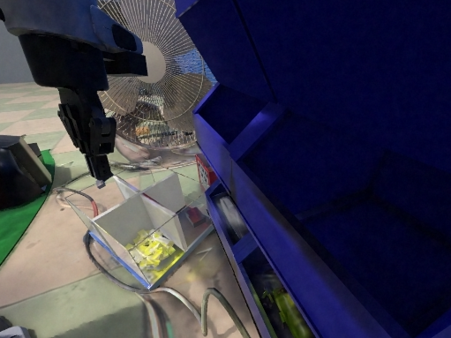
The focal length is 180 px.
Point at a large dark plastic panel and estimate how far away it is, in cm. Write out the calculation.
Pixel: (4, 179)
Edges: (1, 135), (4, 209)
Size in the image = sqrt((4 - 1)**2 + (209 - 135)**2) = 74 px
Actual size ~ 18.0 cm
Distance from the camera = focal length * actual size / size in the image = 180 * 18.0 / 74 = 43.8 cm
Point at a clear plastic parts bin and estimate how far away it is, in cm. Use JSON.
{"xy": [174, 236], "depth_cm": 28.0}
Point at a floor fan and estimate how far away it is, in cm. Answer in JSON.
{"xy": [142, 5], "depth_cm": 43.5}
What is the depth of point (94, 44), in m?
0.219
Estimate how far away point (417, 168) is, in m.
0.191
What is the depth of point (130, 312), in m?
0.256
